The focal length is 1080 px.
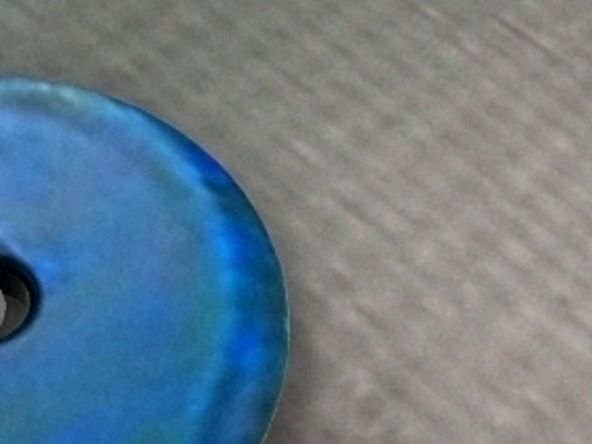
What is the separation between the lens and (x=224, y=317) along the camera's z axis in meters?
0.195

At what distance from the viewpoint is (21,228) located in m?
0.199

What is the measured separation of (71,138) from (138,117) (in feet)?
0.046

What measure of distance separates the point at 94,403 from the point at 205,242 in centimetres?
3.8

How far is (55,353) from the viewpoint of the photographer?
186mm

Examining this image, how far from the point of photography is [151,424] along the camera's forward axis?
18.1 cm

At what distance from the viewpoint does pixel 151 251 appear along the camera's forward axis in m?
0.201

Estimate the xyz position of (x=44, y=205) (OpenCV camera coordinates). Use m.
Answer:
(-0.047, -0.003, 0.203)

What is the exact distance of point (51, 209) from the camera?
203 mm

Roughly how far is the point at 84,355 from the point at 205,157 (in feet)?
0.161

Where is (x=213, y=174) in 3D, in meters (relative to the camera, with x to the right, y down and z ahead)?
(-0.016, -0.009, 0.213)

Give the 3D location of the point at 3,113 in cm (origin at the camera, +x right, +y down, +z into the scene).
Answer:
(-5.7, -2.1, 21.4)

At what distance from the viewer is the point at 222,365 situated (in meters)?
0.190

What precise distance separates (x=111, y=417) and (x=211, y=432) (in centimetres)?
1.7

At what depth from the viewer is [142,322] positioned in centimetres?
19.2

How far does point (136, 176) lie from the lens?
0.210 m
